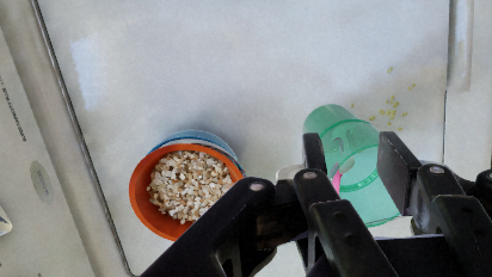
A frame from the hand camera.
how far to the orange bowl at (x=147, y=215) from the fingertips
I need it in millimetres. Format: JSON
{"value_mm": 276}
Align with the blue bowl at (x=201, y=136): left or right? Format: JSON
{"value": "left"}
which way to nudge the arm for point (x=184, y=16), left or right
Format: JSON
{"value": "left"}
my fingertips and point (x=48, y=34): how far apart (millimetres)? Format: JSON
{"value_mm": 346}
